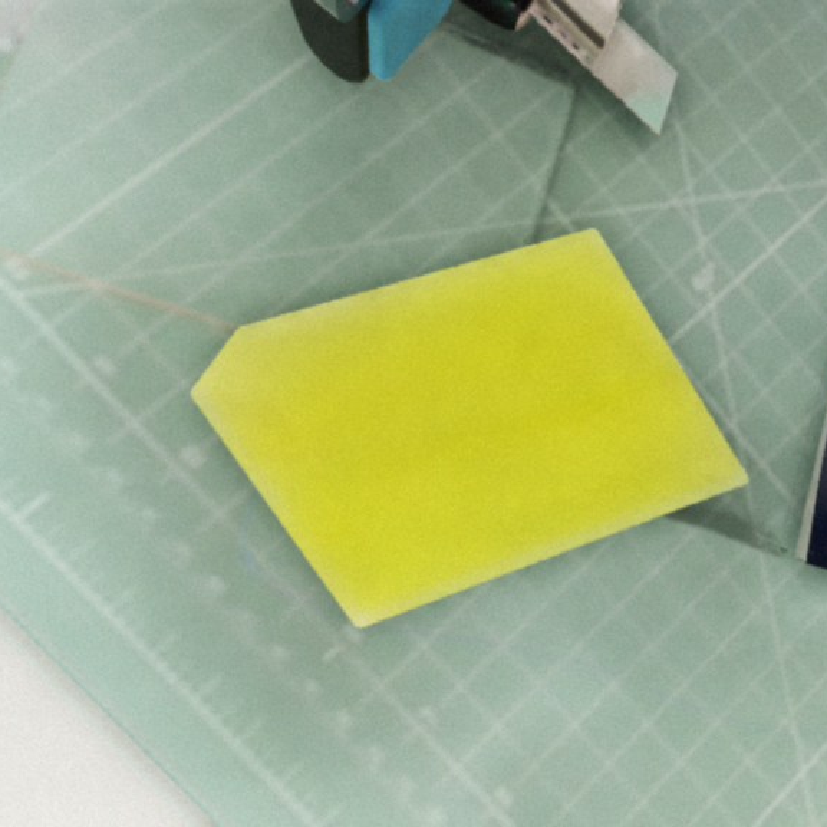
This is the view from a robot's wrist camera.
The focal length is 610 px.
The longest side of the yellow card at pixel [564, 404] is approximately ninety-eight millimetres.
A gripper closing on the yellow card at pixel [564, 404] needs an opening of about seventy millimetres.
